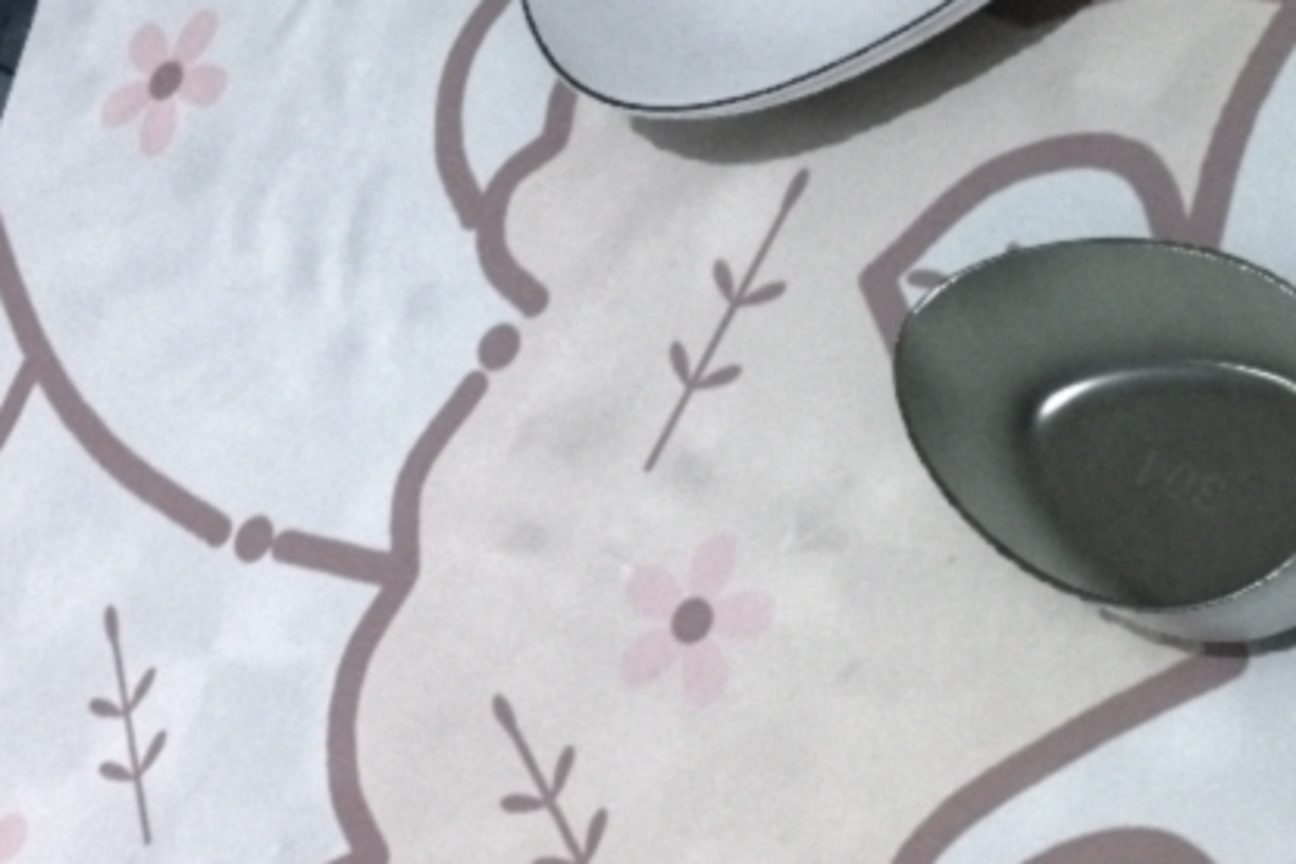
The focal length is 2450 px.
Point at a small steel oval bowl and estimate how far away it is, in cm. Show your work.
Position in the image: (1065, 367)
Endpoints: (1070, 597), (1212, 250)
Apparent size = √((1212 - 1070)² + (597 - 250)²) = 375 px
True size ≈ 8.2 cm
Distance = focal length × true size / apparent size = 2450 × 8.2 / 375 = 53.6 cm
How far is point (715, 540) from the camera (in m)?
0.617
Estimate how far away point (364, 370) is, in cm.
68.7
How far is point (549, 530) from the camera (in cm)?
64.1
